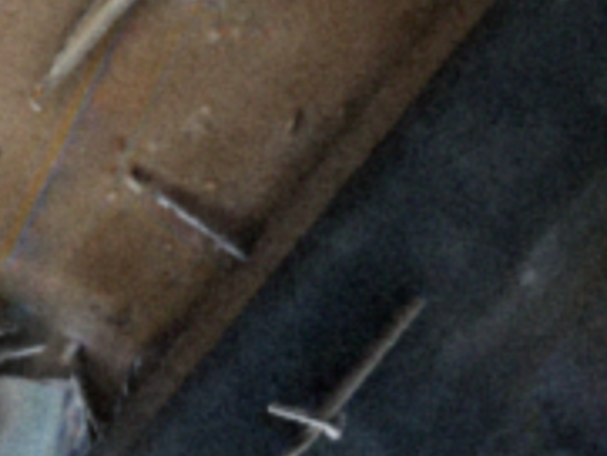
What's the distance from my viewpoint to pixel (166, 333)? 18.6 cm
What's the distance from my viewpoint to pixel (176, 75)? 17.9 cm
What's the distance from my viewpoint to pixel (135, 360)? 18.2 cm
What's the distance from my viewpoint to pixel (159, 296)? 18.4 cm
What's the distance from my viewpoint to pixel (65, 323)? 17.9 cm
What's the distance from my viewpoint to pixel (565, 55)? 15.5 cm
